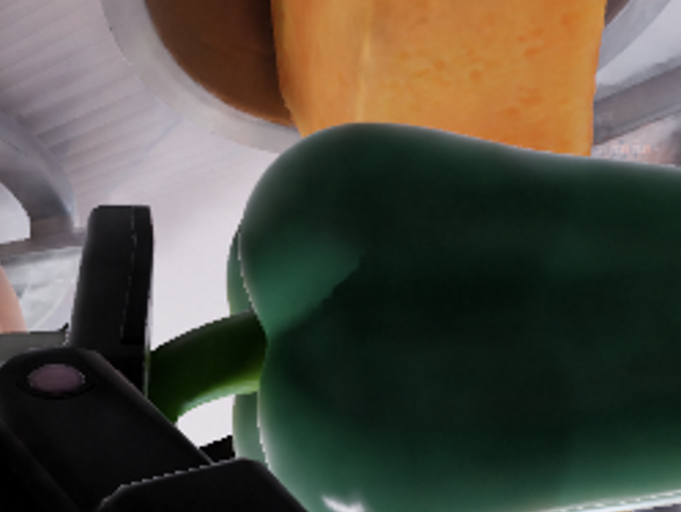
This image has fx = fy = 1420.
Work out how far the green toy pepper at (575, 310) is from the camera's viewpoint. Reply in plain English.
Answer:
It's about 14.4 centimeters away.
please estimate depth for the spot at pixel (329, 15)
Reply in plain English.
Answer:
About 35.1 centimeters from the camera.
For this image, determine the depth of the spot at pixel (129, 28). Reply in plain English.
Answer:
Around 37.7 centimeters.
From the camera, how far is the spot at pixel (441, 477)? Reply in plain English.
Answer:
The depth is 13.6 centimeters.
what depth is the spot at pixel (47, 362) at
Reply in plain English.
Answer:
11.8 centimeters.
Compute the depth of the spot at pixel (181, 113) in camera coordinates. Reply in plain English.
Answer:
Depth: 40.5 centimeters.
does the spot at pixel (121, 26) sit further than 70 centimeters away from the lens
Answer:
No
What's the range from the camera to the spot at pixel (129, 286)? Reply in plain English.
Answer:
About 13.8 centimeters from the camera.
